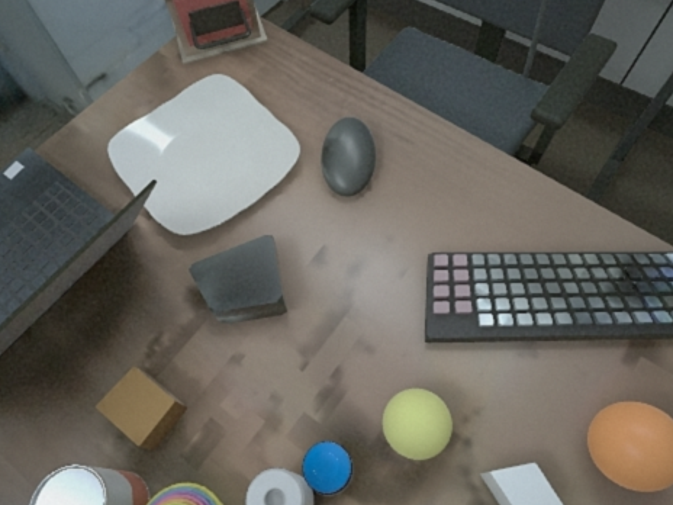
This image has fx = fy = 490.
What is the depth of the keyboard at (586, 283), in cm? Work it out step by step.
True span ~ 9.9 cm
Edges: (586, 252), (587, 340)
Span in the image = sqrt((587 - 586)**2 + (340 - 252)**2) = 88 px
Depth = focal length * true span / span in the image = 490 * 9.9 / 88 = 55.1 cm
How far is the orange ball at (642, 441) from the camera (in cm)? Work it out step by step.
True span ~ 7.4 cm
Edges: (607, 477), (668, 416)
Span in the image = sqrt((668 - 607)**2 + (477 - 416)**2) = 86 px
Depth = focal length * true span / span in the image = 490 * 7.4 / 86 = 42.2 cm
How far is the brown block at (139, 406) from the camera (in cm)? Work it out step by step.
True span ~ 7.3 cm
Edges: (116, 385), (169, 432)
Span in the image = sqrt((169 - 116)**2 + (432 - 385)**2) = 71 px
Depth = focal length * true span / span in the image = 490 * 7.3 / 71 = 50.4 cm
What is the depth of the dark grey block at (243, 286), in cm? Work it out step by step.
True span ~ 8.7 cm
Edges: (206, 301), (281, 271)
Span in the image = sqrt((281 - 206)**2 + (301 - 271)**2) = 81 px
Depth = focal length * true span / span in the image = 490 * 8.7 / 81 = 52.6 cm
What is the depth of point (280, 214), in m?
0.618
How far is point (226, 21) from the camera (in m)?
0.691
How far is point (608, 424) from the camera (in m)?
0.436
